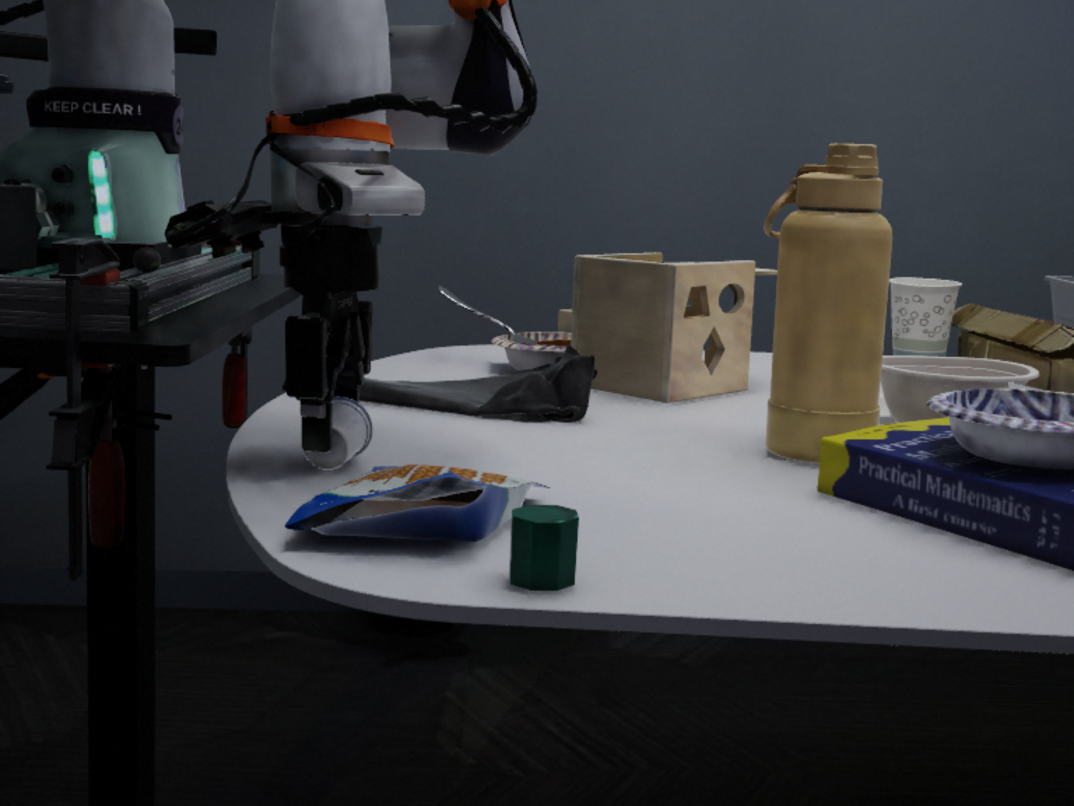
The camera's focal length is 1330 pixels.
The real width of the green block at (x=555, y=552) is roughly four centimetres.
Of the two, the beige water bottle at (x=824, y=379) and the wooden shape sorter cube, the farther is the wooden shape sorter cube.
